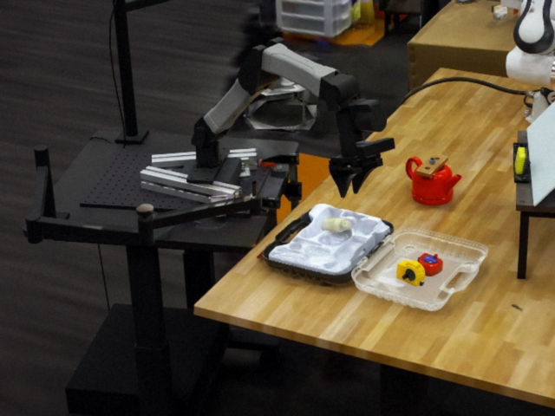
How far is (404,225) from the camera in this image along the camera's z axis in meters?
3.176

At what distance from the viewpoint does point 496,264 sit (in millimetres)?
2995

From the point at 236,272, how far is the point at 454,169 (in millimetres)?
761

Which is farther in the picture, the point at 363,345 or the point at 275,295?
the point at 275,295

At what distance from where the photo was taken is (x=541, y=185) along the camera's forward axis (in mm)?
2859

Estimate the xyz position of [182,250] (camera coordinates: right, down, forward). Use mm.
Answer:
(-337, 153, 4554)

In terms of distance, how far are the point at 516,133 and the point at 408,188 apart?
1.501 feet

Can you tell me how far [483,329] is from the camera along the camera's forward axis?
108.62 inches

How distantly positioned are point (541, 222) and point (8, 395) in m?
1.684

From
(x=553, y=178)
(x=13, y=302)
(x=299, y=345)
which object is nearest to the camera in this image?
(x=553, y=178)

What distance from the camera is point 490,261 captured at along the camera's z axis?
118.51 inches

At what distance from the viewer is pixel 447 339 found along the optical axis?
2.732 metres

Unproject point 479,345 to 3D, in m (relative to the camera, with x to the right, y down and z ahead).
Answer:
(0.426, 0.290, 2.708)

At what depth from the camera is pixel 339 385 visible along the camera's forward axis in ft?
12.514

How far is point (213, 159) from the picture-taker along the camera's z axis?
10.880 feet

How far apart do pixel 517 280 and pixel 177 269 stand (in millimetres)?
1754

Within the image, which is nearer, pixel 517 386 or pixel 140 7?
pixel 517 386
